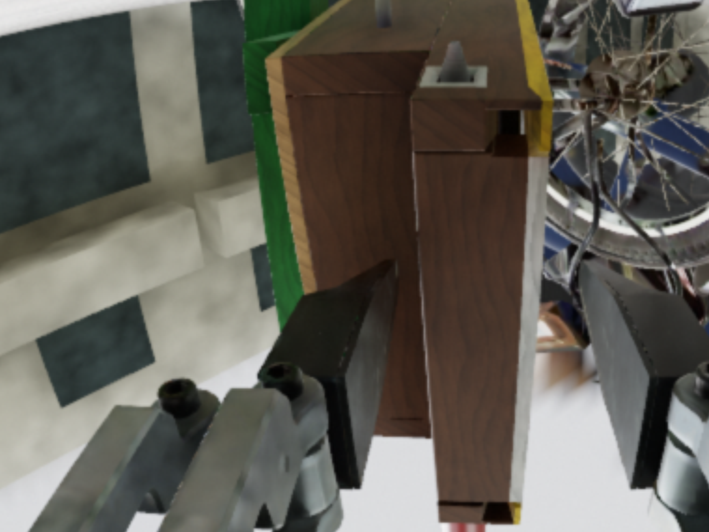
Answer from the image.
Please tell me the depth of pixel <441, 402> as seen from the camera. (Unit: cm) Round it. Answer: 15 cm.
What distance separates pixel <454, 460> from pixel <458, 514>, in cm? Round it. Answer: 3 cm.
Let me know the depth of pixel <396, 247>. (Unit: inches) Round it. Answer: 7 in.
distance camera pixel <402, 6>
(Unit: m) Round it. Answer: 0.18 m.
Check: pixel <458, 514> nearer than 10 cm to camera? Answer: Nope.
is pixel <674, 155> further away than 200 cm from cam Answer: Nope.
